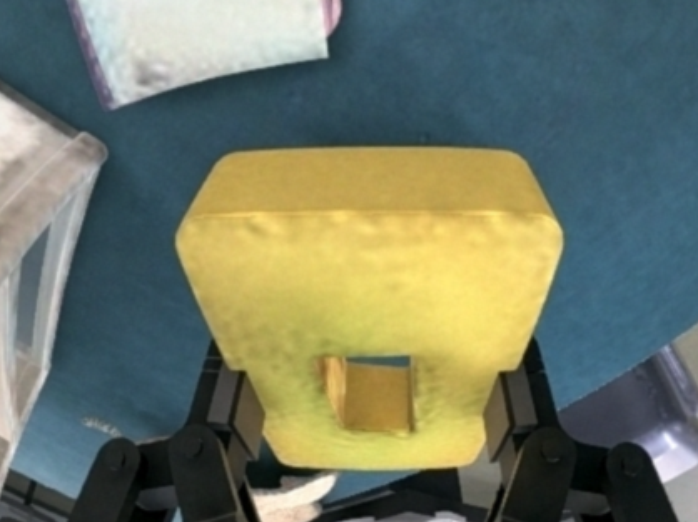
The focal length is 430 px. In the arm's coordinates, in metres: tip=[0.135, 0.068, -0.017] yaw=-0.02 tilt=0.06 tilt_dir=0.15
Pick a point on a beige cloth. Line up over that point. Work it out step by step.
Beige cloth: pixel (273, 514)
Where the gripper would land: (367, 197)
Gap right in the picture: about -0.104 m
Gap up in the picture: about -0.332 m
Picture right, in the arm's axes = (cos(yaw), sin(yaw)) = (cos(-0.02), sin(-0.02)) = (1.000, -0.020)
Picture up, in the arm's axes = (-sin(yaw), cos(yaw)) = (0.020, 1.000)
Move = gap right * picture right + gap up * picture up = -0.104 * (1.000, -0.020) + (-0.332) * (0.020, 1.000) = (-0.111, -0.330) m
Target = tip + move = (0.135, 0.068) + (-0.111, -0.330) = (0.024, -0.262) m
Length of the move = sqrt((-0.111)^2 + (-0.330)^2) = 0.348 m
Lined up before the move (within 0.02 m)? 0.348 >= 0.02, so no
